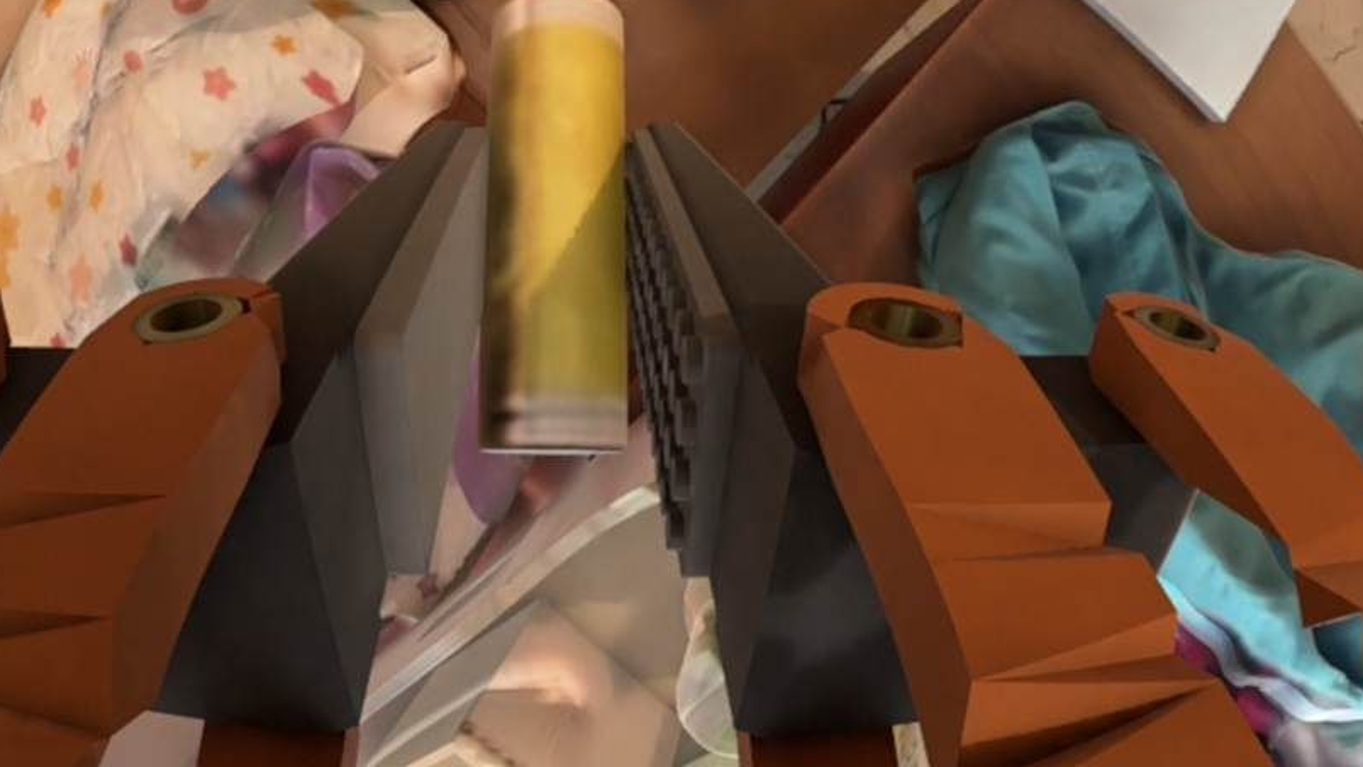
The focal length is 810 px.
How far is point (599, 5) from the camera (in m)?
0.10
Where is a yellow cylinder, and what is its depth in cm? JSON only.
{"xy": [551, 382], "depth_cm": 9.3}
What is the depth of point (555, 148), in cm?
9.8
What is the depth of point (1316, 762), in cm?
13.6
